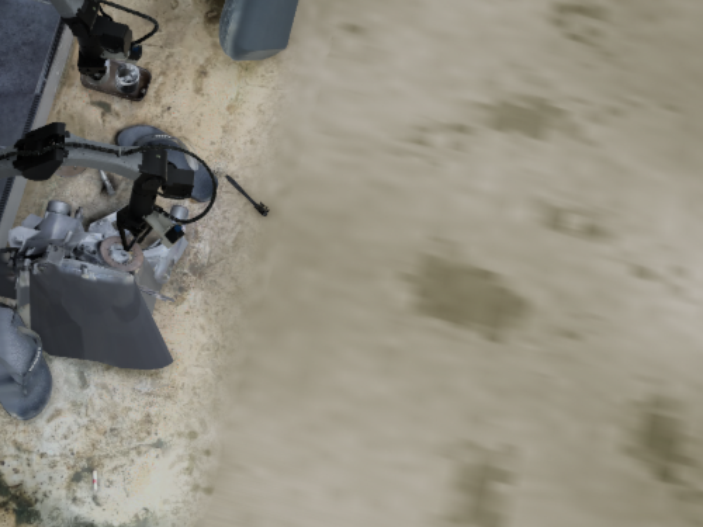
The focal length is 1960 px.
Report the depth value at the grey flip flop at pixel (7, 360). Measure in feet. Reply in plain English.
I'd estimate 14.7 feet.

Please tell me the depth of the grey metal mechanical assembly at pixel (78, 284) as seen from the camera. Measure in feet. Reply in plain English.
Somewhere near 14.1 feet.

Please report the distance between the lens and point (101, 160). Measure in feet. Reply in plain English.
The depth is 13.8 feet.

Say how far the grey flip flop at pixel (7, 360) is from the grey metal mechanical assembly at pixel (78, 284). Measure in feet. Reply in plain English.
The distance is about 1.0 feet.

What is the Euclidean distance between point (6, 155) and point (101, 160)? Measure in feet. Reply in plain English.
~0.7 feet

Where along the depth axis is point (128, 224), counting from the camera? Measure in feet. Reply in plain English.
Estimated at 14.3 feet.

How far back from the lens is point (44, 174)? Measure in feet. Reply in plain English.
The camera is 13.8 feet from point (44, 174).

Please determine how far apart point (128, 224) and point (44, 174) are. Measure in feet. Reply in plain English.
Approximately 0.8 feet.

